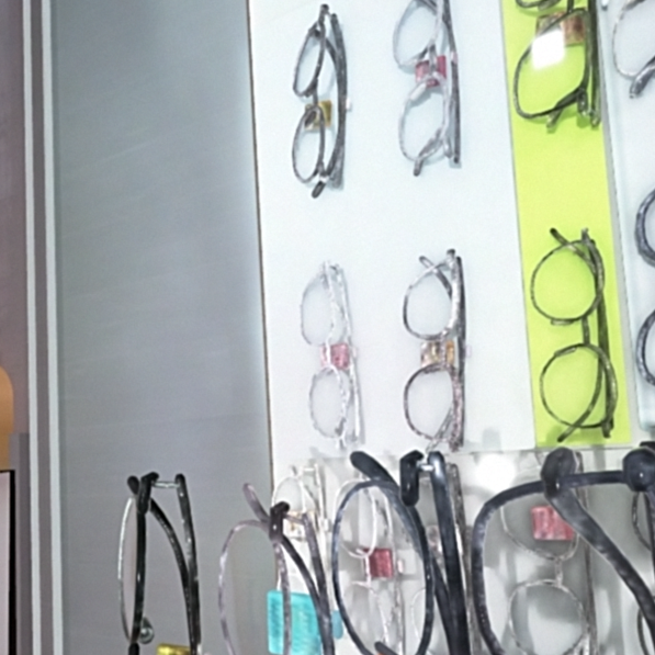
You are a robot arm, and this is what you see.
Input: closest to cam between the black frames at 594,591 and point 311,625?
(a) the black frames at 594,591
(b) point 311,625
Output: a
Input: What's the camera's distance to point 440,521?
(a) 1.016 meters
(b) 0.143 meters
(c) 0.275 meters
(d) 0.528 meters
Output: b
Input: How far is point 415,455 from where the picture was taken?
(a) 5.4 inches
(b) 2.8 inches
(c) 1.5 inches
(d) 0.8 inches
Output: a
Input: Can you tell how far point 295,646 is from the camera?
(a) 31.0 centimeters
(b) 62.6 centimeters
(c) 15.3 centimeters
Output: c
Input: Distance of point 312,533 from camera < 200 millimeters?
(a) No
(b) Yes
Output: b
